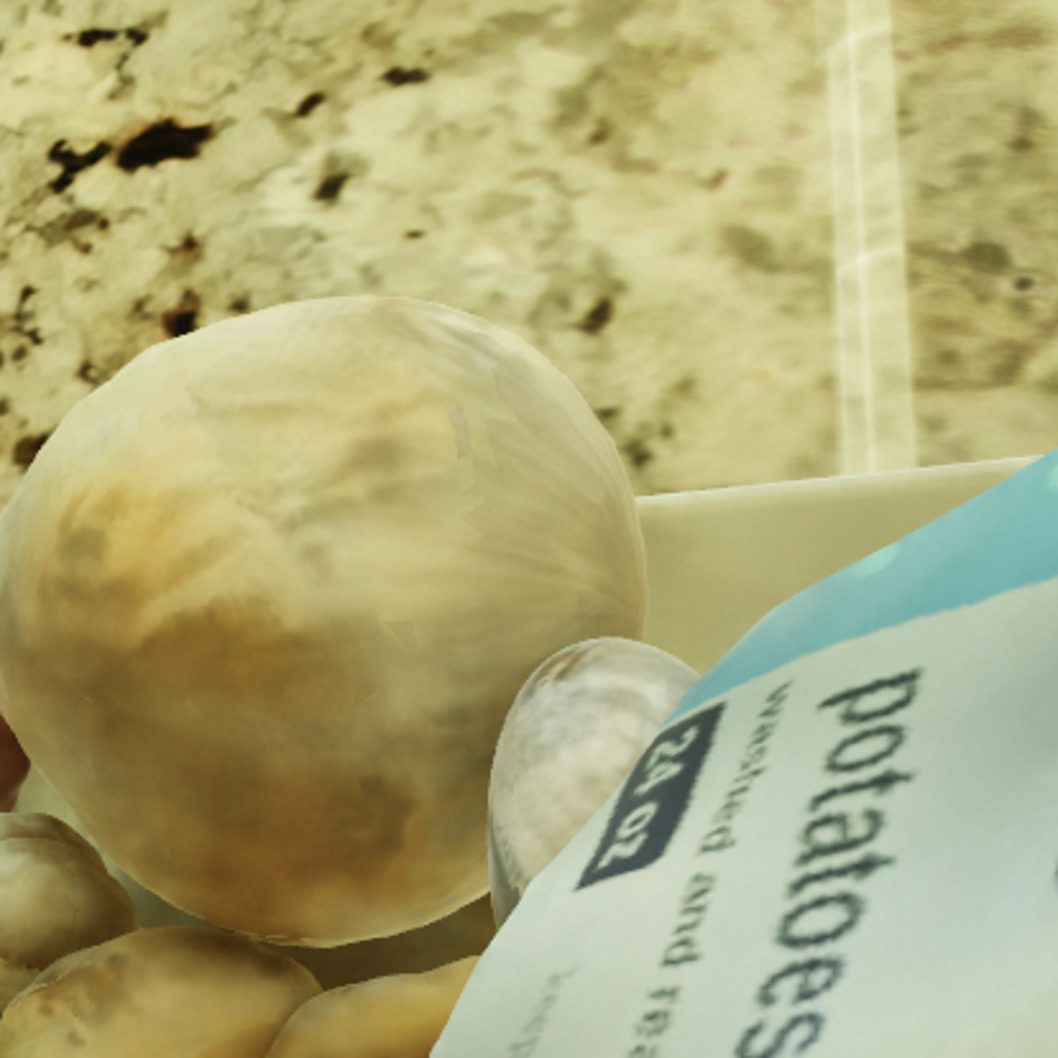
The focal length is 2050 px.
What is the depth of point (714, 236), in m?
0.39
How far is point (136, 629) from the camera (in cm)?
26.1
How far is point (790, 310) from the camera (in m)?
0.38
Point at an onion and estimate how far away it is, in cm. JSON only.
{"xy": [221, 665], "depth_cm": 25.7}
